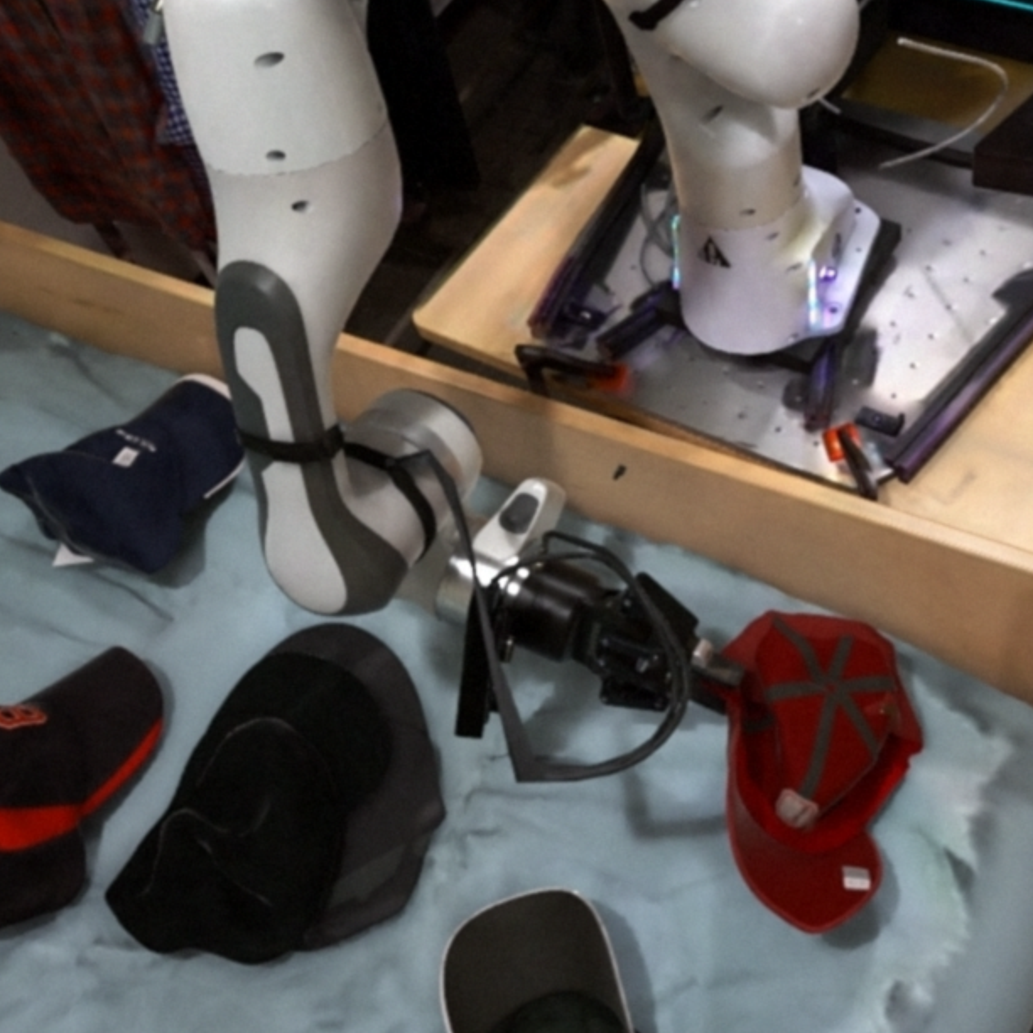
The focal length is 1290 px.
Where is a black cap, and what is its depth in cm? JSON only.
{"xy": [267, 814], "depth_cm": 103.0}
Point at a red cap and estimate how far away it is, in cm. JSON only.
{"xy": [826, 691], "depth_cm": 95.8}
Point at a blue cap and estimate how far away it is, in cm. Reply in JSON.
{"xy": [191, 432], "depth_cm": 125.7}
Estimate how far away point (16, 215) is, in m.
2.158
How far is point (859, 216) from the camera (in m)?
1.264
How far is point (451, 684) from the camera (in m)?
1.127
